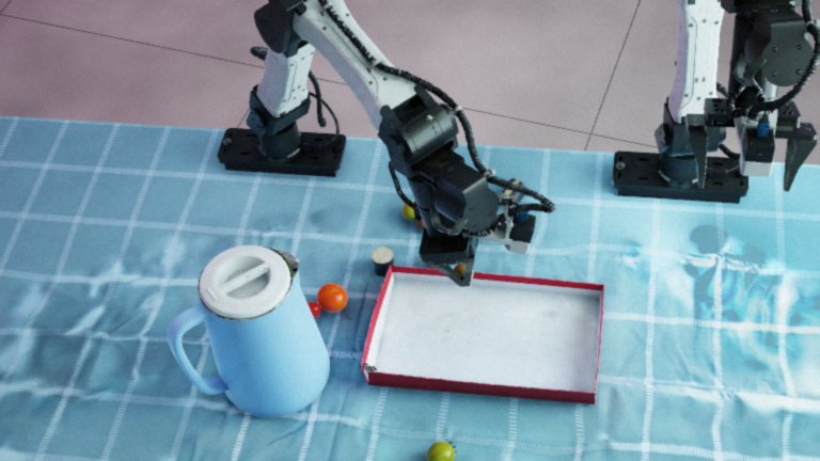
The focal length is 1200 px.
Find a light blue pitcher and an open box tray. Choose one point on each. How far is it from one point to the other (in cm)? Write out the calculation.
Light blue pitcher: pixel (288, 352), depth ~ 153.6 cm
Open box tray: pixel (467, 351), depth ~ 166.8 cm
Gap across the image ~ 23.5 cm
Depth gap = 166.8 - 153.6 = 13.2 cm
Distance = sqrt(gap across the image**2 + depth gap**2) = sqrt(23.5**2 + 13.2**2) = 27.0 cm
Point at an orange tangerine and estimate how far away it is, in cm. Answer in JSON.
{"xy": [338, 297], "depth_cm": 170.5}
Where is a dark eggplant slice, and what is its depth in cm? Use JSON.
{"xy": [379, 263], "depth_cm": 174.1}
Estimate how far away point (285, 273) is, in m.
1.499
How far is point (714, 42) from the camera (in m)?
1.608
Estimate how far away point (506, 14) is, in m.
3.030
